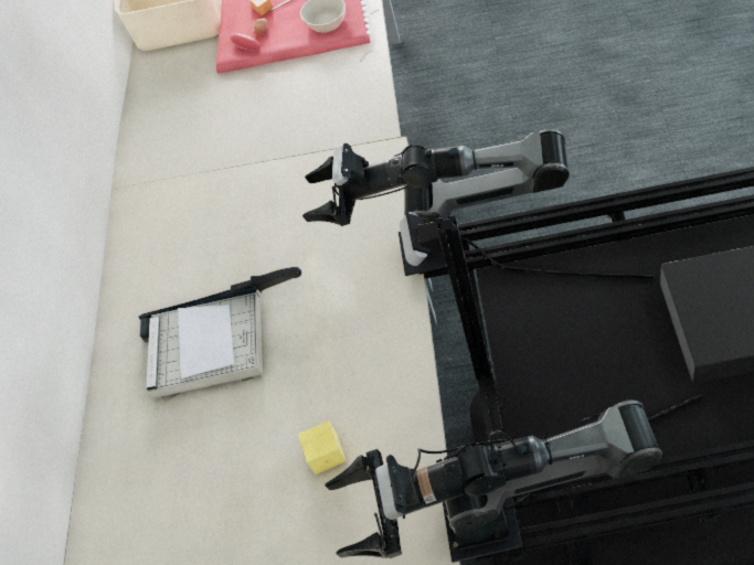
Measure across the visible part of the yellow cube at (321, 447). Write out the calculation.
True span ≈ 8.1 cm
Opposite edges: (312, 427), (330, 467)
Span in pixels = √((330 - 312)² + (467 - 427)²) = 44 px
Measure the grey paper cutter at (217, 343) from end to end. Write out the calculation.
True span ≈ 22.6 cm
Opposite edges: (147, 359), (261, 334)
Span in pixels = √((261 - 147)² + (359 - 334)²) = 117 px
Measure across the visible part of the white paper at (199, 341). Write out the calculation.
True span ≈ 10.6 cm
Opposite edges: (180, 343), (231, 339)
Span in pixels = √((231 - 180)² + (343 - 339)²) = 51 px
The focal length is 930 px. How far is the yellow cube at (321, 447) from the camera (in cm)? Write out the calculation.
Depth = focal length × true span / span in pixels = 930 × 8.1 / 44 = 171.2 cm
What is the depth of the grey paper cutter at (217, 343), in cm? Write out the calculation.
Depth = focal length × true span / span in pixels = 930 × 22.6 / 117 = 179.6 cm
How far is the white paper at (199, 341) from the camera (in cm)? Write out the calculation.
Depth = focal length × true span / span in pixels = 930 × 10.6 / 51 = 193.3 cm
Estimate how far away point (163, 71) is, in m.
2.43
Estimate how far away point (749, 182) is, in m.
2.00
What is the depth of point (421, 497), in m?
1.39
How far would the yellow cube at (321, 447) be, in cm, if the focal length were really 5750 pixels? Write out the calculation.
Depth = focal length × true span / span in pixels = 5750 × 8.1 / 44 = 1058.5 cm
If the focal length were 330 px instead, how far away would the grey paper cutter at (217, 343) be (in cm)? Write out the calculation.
Depth = focal length × true span / span in pixels = 330 × 22.6 / 117 = 63.7 cm
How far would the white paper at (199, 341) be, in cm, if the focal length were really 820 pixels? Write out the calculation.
Depth = focal length × true span / span in pixels = 820 × 10.6 / 51 = 170.4 cm
